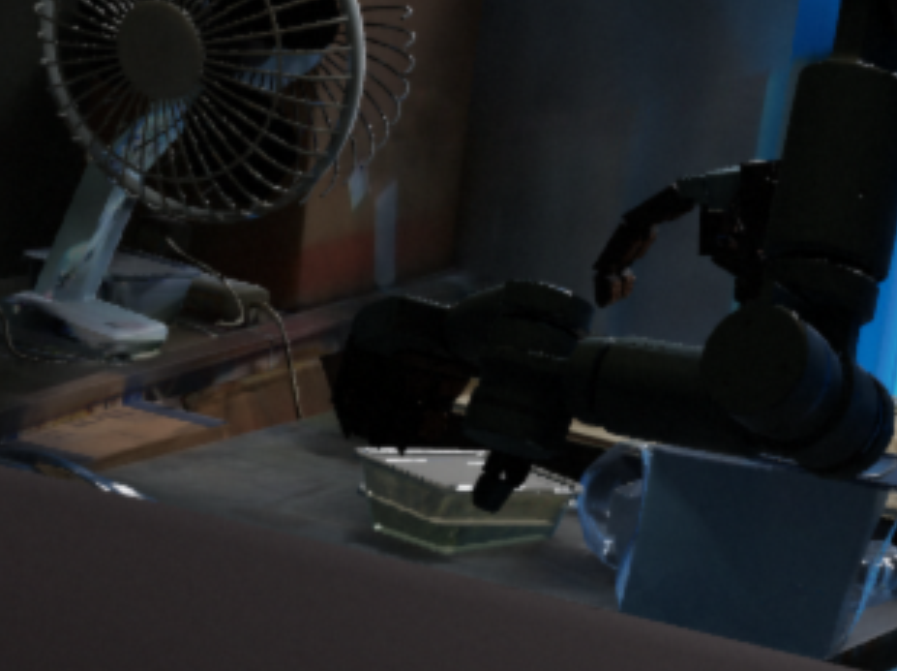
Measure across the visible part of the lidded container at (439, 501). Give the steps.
Actual span ≈ 14.6 cm
Edge pixels: (366, 486), (559, 519)
Apparent span = sqrt((559 - 366)^2 + (519 - 486)^2) = 196 px
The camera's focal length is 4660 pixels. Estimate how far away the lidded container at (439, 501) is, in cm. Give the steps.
Depth = focal length * actual span / apparent span = 4660 * 14.6 / 196 = 347.1 cm
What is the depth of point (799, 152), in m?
2.926
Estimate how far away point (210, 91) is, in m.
3.621
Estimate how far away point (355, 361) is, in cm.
329.8
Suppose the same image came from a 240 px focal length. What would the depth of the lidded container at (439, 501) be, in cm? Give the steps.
Depth = focal length * actual span / apparent span = 240 * 14.6 / 196 = 17.9 cm
